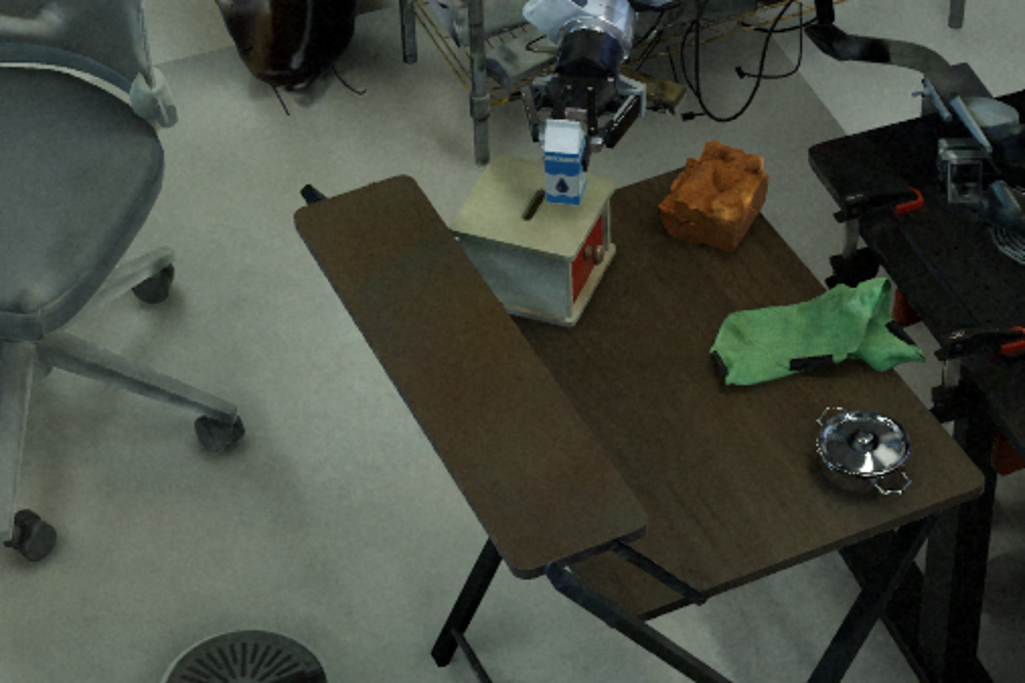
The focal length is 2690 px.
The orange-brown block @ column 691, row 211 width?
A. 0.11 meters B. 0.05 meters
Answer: A
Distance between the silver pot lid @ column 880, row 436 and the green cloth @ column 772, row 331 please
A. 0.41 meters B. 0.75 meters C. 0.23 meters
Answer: C
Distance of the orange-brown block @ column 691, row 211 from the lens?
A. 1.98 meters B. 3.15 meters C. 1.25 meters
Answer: B
